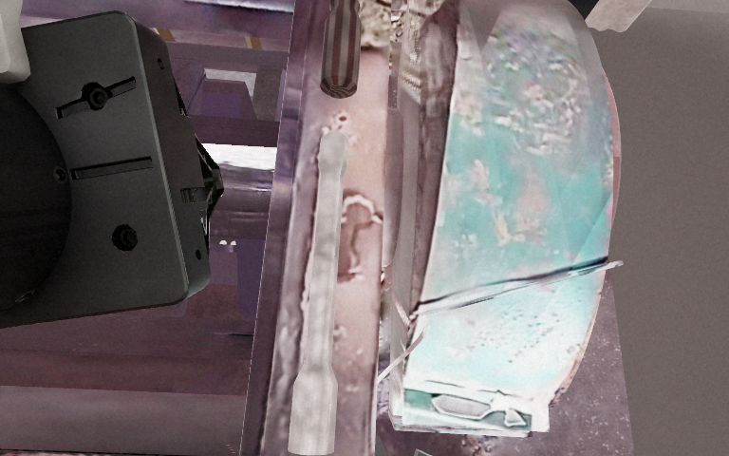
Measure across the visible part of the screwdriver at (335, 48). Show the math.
Actual size ~ 2.0 cm
Edges: (322, 47), (360, 50)
Size in pixels = sqrt((360 - 322)**2 + (50 - 47)**2) = 38 px
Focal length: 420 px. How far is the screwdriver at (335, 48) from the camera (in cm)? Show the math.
Depth = focal length * actual size / size in pixels = 420 * 2.0 / 38 = 22.1 cm
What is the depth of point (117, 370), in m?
0.445
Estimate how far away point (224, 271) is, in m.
0.677
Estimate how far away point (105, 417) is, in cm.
26.5
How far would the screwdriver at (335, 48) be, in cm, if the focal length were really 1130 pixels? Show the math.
Depth = focal length * actual size / size in pixels = 1130 * 2.0 / 38 = 59.5 cm
